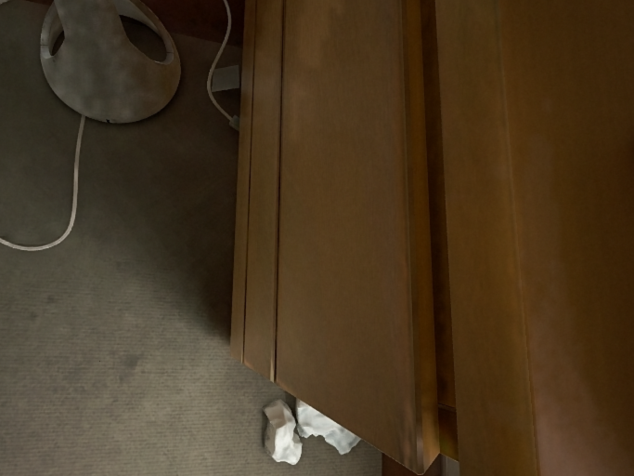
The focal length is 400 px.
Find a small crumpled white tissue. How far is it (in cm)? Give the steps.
Location: (278, 425)
Opposite edges: (280, 399), (284, 460)
Apparent span = √((284 − 280)² + (460 − 399)²) = 61 px
Actual span ≈ 11.2 cm
Distance = focal length × actual span ÷ apparent span = 400 × 11.2 ÷ 61 = 73.4 cm
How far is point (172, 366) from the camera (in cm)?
76.4
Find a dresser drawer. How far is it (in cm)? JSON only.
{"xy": [359, 79], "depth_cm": 17.3}
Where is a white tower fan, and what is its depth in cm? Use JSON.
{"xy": [120, 88], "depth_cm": 73.0}
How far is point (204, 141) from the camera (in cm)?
84.9
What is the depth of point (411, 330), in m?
0.12
